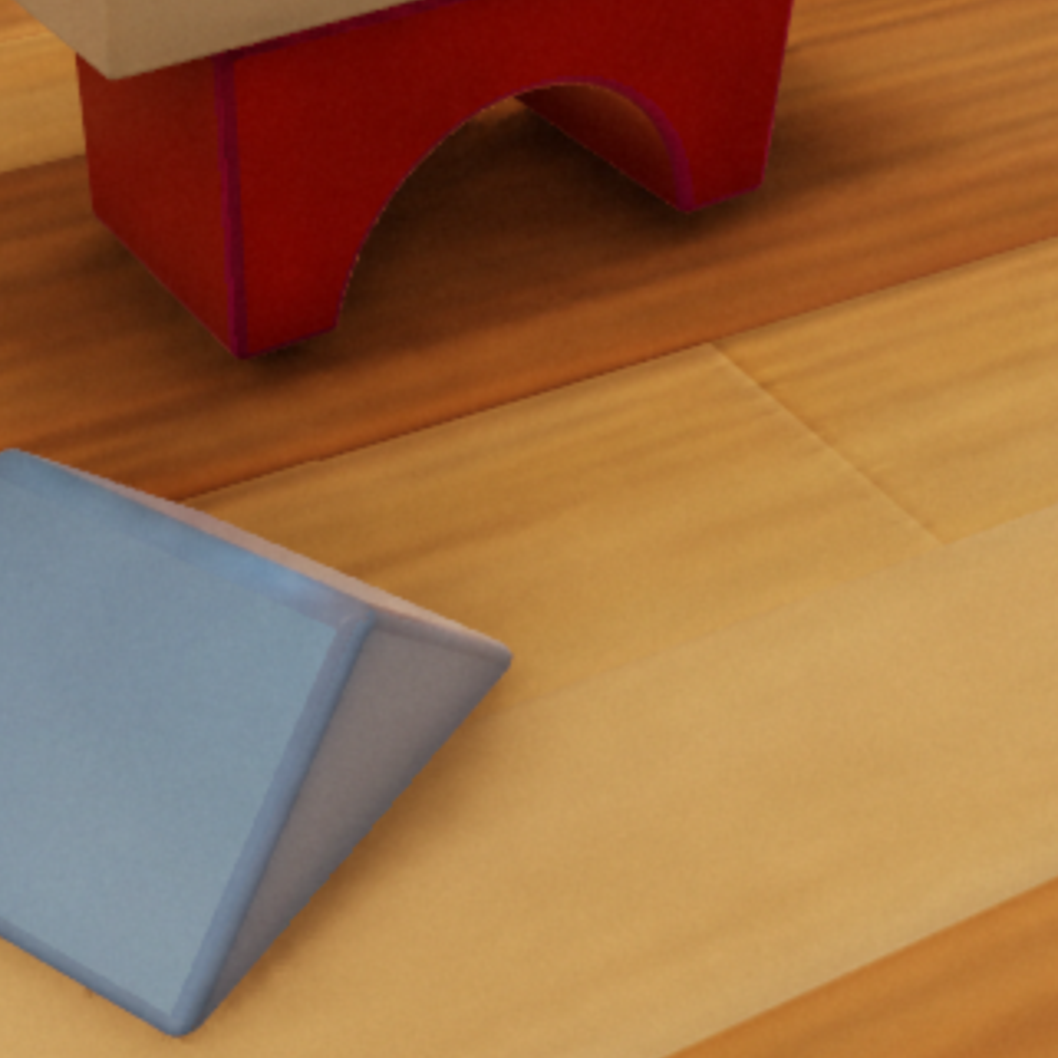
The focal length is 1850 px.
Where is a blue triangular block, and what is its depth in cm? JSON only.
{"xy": [173, 809], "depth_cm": 11.1}
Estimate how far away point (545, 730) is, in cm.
12.9
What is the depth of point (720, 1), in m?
0.165
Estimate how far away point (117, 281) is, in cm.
17.3
